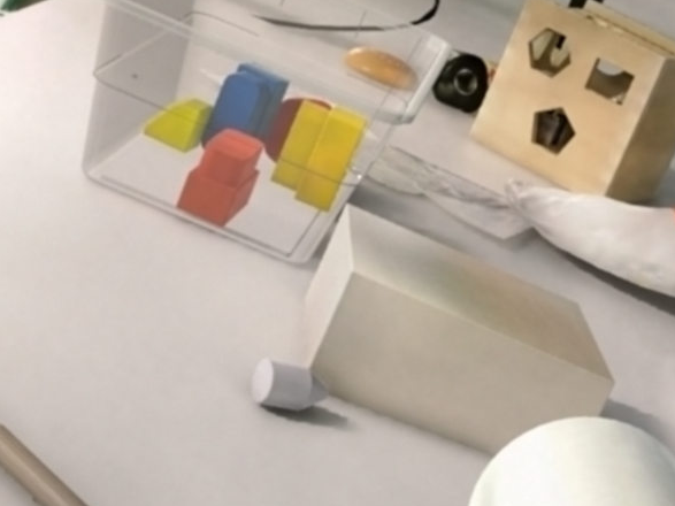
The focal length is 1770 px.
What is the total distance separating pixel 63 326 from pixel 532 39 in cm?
77.3

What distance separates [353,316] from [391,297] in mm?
22

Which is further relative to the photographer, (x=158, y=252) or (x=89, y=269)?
(x=158, y=252)

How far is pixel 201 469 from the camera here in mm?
779

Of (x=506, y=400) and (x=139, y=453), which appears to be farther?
(x=506, y=400)

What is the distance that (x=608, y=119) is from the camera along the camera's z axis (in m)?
1.51

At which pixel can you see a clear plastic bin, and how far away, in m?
(202, 46), 1.026 m

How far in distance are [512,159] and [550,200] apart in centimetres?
23.7

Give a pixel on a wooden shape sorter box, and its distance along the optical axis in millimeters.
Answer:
(654, 124), 1535 millimeters

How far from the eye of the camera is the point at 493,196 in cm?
140.6

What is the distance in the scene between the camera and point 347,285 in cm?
88.9

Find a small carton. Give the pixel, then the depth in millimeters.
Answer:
(370, 349), 899 millimeters

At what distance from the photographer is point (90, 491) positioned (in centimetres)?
72.5

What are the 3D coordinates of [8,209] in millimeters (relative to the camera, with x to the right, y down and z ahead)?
(-179, -24, 981)

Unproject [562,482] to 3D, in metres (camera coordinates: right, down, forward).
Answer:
(0.087, 0.088, 0.681)

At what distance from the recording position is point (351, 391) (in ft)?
2.97

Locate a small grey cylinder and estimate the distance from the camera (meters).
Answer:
[276, 375], 0.857 meters

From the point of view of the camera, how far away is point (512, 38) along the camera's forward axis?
60.95 inches

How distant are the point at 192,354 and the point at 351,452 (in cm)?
9.8

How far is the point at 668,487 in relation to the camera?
0.69 m
